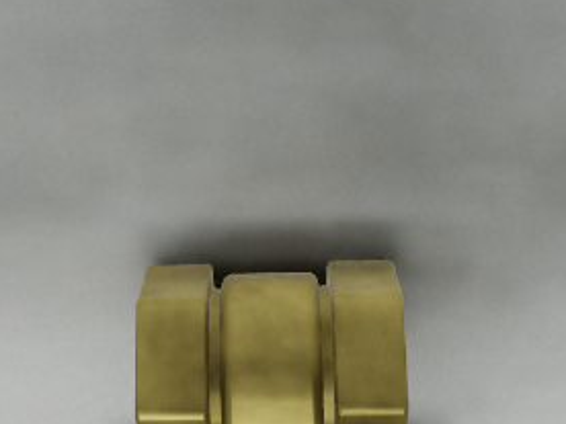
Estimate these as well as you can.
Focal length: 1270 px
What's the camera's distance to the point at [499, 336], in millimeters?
182 millimeters

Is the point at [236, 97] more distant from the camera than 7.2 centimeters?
yes

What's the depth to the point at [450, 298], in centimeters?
17.1 centimeters

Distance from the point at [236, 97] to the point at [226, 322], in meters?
0.030 meters

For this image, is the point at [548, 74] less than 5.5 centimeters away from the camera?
no

